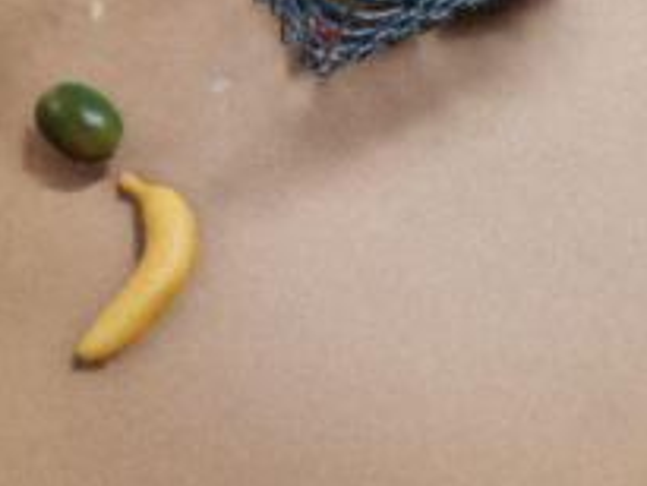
Report the depth value at the spot at (x=405, y=336). In inches, please. Answer: It's 20.6 inches away.
What's the range from the camera to the banana at (x=153, y=298) (inches)? Answer: Around 17.4 inches.
In terms of distance to the camera, which is greater: the spot at (x=235, y=219) or the spot at (x=639, y=209)? Answer: The more distant is the spot at (x=639, y=209).
Which is closest to the camera between the spot at (x=550, y=112) and the spot at (x=140, y=89)? Answer: The spot at (x=140, y=89) is in front.
Can you tell how far the spot at (x=181, y=39) is from the camera (inches)? Answer: The depth is 22.0 inches.
